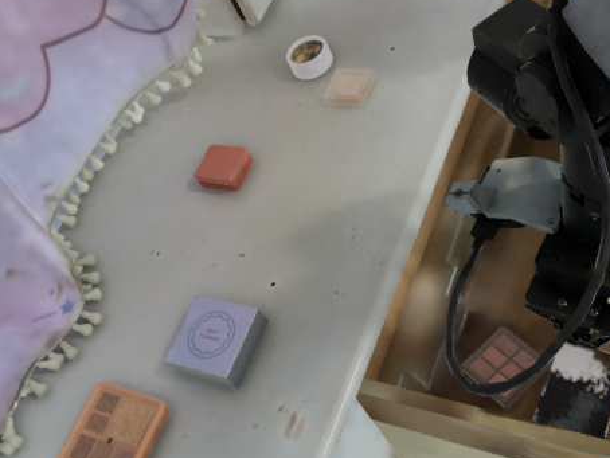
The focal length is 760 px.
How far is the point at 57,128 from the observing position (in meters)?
0.759

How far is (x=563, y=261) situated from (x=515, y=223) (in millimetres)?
58

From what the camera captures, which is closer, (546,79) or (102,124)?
(546,79)

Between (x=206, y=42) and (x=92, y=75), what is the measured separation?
12.7cm

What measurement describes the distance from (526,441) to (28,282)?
430 millimetres

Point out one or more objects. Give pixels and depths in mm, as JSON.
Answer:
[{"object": "small white round jar", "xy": [325, 54], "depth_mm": 780}, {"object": "peach square eyeshadow palette", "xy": [98, 434], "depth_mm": 613}, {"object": "coral red blush compact", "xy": [229, 160], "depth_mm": 738}, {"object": "lavender cosmetic box", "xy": [210, 344], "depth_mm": 616}, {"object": "small translucent square compact", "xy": [352, 86], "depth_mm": 748}]

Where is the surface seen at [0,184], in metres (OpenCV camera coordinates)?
(-0.267, -0.039, 0.663)

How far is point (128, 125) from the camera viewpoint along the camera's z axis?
2.720 ft

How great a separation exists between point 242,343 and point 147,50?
34.9 cm

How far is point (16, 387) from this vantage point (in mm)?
677

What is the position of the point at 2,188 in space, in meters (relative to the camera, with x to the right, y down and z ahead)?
(-0.265, -0.035, 0.660)

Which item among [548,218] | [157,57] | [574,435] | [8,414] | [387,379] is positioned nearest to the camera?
[548,218]

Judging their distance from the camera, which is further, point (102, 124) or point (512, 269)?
point (102, 124)

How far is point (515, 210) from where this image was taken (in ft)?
1.688

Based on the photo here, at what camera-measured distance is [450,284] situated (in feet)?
2.518

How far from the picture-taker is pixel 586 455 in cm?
56.0

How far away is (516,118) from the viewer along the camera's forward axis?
42.3cm

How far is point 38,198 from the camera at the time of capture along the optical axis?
30.11 inches
